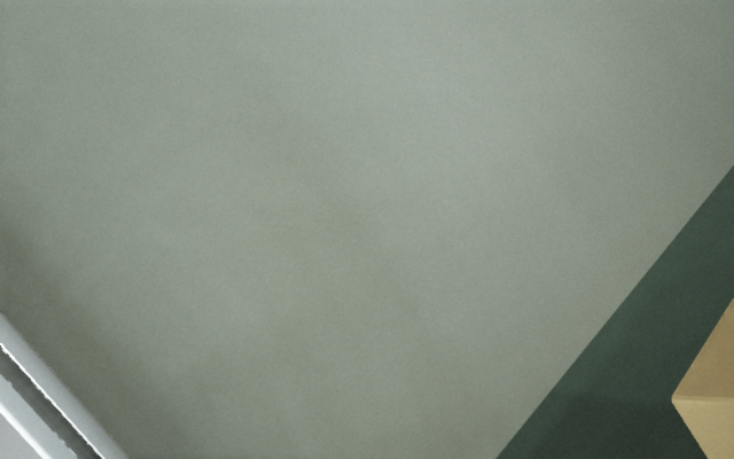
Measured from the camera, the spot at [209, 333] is 58 cm away.
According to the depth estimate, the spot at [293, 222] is 61 cm from the camera.
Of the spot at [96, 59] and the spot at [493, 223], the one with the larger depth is the spot at [493, 223].
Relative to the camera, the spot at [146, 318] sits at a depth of 56 cm.
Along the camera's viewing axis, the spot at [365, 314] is 63 cm out.
